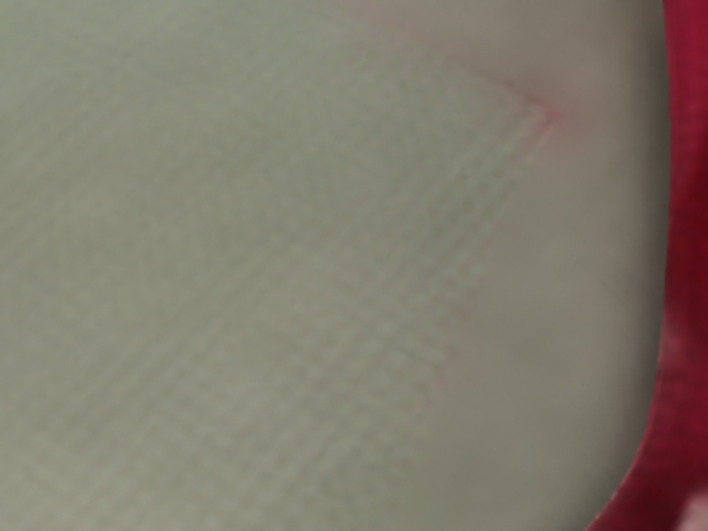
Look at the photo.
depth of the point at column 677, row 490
129 mm.
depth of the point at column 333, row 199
158 mm.
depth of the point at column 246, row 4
175 mm.
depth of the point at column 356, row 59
169 mm.
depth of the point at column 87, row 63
171 mm.
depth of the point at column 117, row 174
162 mm.
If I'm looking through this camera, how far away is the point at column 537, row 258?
152 mm.
